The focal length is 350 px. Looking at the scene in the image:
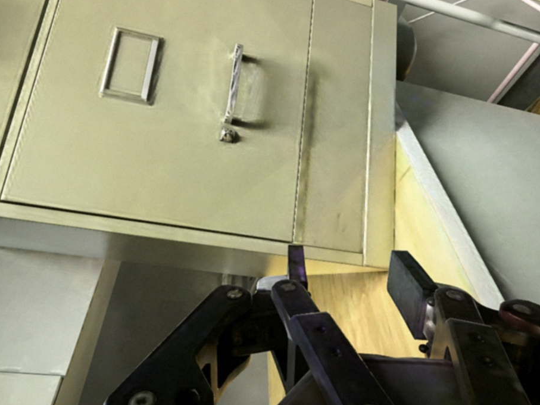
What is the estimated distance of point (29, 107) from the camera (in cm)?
35.7

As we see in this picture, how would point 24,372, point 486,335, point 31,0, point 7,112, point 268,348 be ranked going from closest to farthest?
point 486,335, point 268,348, point 7,112, point 31,0, point 24,372

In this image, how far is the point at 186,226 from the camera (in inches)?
14.73

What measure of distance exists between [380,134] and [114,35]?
1.130ft

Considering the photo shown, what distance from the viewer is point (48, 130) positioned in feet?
1.173

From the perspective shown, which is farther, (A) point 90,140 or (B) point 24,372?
(B) point 24,372

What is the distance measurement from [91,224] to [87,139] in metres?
0.092

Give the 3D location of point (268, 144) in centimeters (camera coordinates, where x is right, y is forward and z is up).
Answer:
(-0.2, 42.0, 6.9)

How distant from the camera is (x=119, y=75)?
1.280ft

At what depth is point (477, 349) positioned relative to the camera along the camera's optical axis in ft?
0.293

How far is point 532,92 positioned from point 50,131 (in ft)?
5.038

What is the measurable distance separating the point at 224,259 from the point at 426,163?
0.308 m

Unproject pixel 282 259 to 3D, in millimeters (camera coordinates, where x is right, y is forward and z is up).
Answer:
(15, 445, -73)

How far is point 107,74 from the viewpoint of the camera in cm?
38.5

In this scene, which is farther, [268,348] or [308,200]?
[308,200]

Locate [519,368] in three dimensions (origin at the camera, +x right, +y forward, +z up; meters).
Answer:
(0.079, 0.115, -0.053)

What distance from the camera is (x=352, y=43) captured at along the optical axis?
19.09 inches

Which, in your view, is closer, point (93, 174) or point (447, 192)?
point (93, 174)

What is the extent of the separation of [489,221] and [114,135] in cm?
44.1

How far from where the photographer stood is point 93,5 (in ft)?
1.311

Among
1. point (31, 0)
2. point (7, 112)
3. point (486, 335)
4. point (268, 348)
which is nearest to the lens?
point (486, 335)

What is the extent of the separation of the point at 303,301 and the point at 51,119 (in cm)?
36.4

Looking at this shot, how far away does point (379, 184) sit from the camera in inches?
17.57
